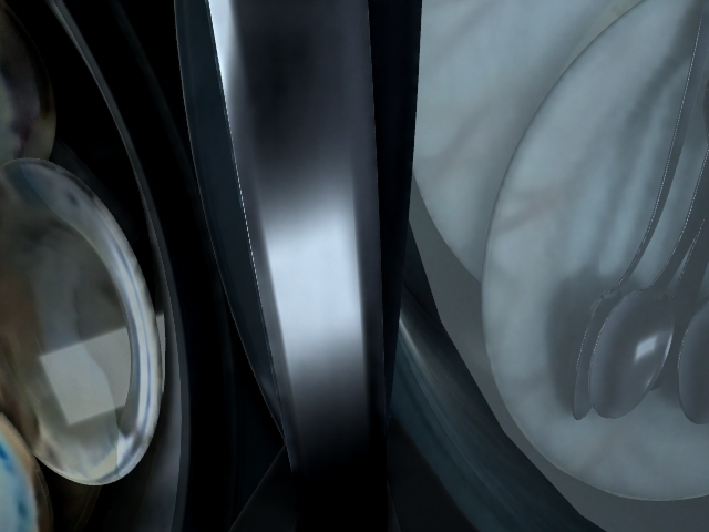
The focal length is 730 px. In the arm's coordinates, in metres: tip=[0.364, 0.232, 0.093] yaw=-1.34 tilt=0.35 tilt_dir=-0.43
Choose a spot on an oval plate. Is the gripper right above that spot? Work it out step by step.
Oval plate: at (146, 410)
Where the gripper would land: (285, 328)
Gap right in the picture ≈ -0.041 m
Gap up in the picture ≈ -0.057 m
Picture right, in the arm's axes = (cos(yaw), sin(yaw)) = (cos(-1.34), sin(-1.34)) = (0.229, -0.973)
Picture up, in the arm's axes = (-sin(yaw), cos(yaw)) = (0.973, 0.229)
Move = gap right × picture right + gap up × picture up = -0.041 × (0.229, -0.973) + (-0.057) × (0.973, 0.229) = (-0.065, 0.027) m
Target = tip + move = (0.364, 0.232) + (-0.065, 0.027) = (0.299, 0.259) m
Distance to move = √((-0.065)² + 0.027²) = 0.070 m
Lined up (within 0.02 m)? 0.070 ≥ 0.02, so no
